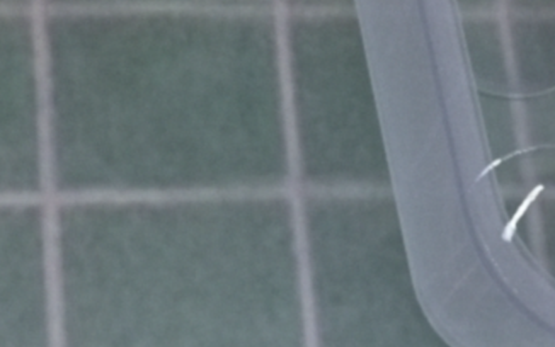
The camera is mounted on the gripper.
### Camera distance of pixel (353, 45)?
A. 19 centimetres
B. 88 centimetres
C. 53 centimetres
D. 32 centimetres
D

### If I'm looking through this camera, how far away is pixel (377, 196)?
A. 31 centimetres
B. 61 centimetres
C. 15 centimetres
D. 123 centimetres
A

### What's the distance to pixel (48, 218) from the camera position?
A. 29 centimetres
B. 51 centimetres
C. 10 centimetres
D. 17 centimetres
A

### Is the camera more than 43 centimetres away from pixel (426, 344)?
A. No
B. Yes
A

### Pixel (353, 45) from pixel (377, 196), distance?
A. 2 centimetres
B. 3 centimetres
B

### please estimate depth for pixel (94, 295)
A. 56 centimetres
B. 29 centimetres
B

